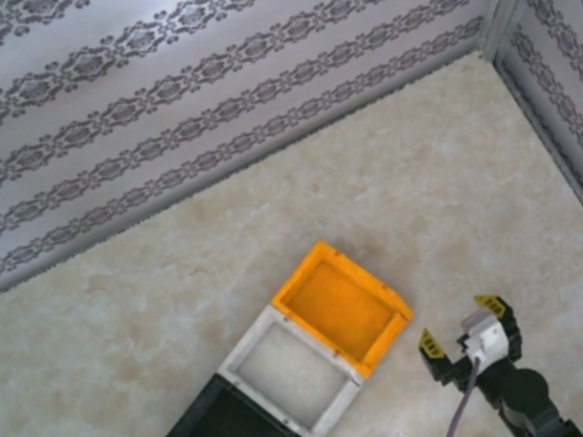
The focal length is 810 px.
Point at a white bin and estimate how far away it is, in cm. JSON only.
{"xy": [275, 381], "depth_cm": 122.9}
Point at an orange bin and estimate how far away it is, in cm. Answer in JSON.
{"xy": [362, 327], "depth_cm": 125.7}
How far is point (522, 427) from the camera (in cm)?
98.9
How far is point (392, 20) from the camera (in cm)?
115.0
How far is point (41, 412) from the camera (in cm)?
120.2
